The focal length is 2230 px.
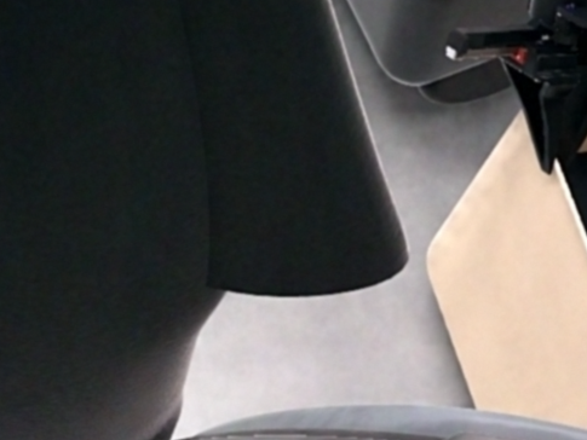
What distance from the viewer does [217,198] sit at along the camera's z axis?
2.339 ft

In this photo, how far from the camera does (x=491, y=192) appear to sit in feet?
4.851

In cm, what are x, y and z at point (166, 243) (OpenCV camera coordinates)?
(-4.2, 0.8, 73.2)

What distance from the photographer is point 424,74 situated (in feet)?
5.281

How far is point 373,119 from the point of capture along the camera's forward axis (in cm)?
171.4

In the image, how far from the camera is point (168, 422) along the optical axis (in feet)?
3.259

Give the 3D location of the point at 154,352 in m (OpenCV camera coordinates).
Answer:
(-0.051, 0.048, 0.811)

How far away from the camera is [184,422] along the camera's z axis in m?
1.609

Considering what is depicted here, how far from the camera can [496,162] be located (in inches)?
57.87

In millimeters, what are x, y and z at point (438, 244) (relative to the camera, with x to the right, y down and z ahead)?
(102, 18, 1574)

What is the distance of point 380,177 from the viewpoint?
717 millimetres

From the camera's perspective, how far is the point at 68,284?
747 millimetres
